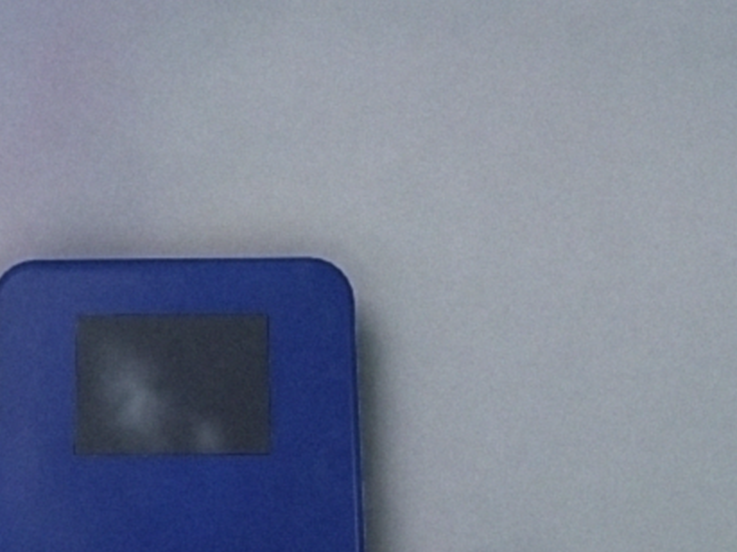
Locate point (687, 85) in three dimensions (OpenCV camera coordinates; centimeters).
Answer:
(5.6, -3.5, 18.9)

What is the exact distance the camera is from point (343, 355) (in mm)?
145

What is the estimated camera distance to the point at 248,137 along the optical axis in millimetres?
173

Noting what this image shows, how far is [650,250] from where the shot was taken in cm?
18.1

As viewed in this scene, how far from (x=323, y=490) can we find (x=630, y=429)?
2.36 inches

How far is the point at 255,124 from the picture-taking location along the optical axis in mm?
173

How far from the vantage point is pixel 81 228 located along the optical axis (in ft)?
0.540

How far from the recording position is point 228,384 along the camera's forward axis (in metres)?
0.140

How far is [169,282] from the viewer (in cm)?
14.2

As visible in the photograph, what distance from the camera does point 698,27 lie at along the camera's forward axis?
0.628 ft

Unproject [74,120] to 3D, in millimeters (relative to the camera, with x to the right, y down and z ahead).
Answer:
(-53, -28, 168)

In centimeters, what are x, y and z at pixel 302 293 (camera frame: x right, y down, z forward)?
(-1.0, 0.2, 14.5)

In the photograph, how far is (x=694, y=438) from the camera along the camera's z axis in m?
0.176

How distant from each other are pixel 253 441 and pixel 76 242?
0.051m
